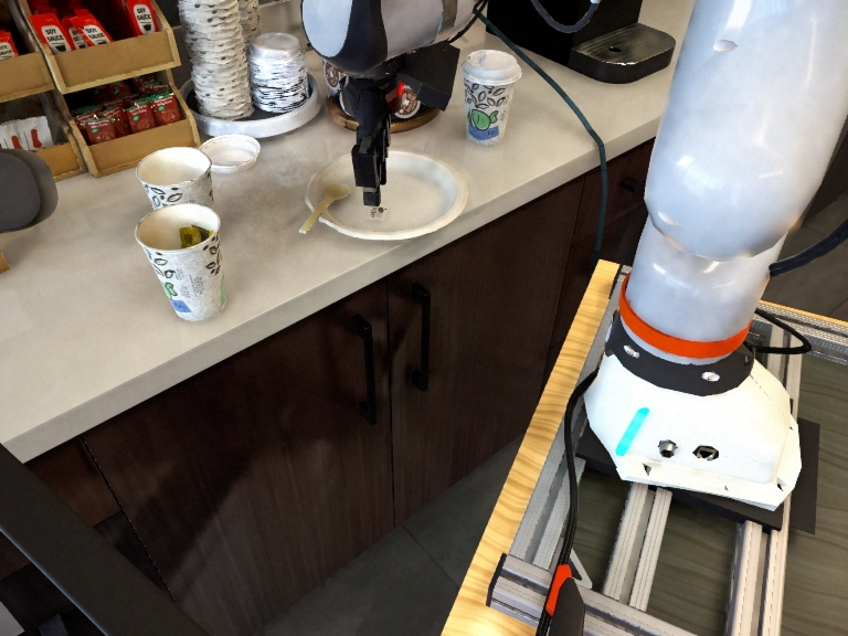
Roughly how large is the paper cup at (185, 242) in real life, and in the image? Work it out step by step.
Physical size ≈ 13.1 cm
Opposite edges: (165, 205), (222, 309)
Size in the image = √((222 − 165)² + (309 − 205)²) = 119 px
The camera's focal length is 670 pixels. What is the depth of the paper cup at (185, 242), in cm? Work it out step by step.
Depth = focal length × physical size ÷ size in the image = 670 × 13.1 ÷ 119 = 73.8 cm
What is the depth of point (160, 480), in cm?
85.8
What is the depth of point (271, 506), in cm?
105.7
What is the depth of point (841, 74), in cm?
40.3
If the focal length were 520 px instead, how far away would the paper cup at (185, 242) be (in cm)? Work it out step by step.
Depth = focal length × physical size ÷ size in the image = 520 × 13.1 ÷ 119 = 57.2 cm
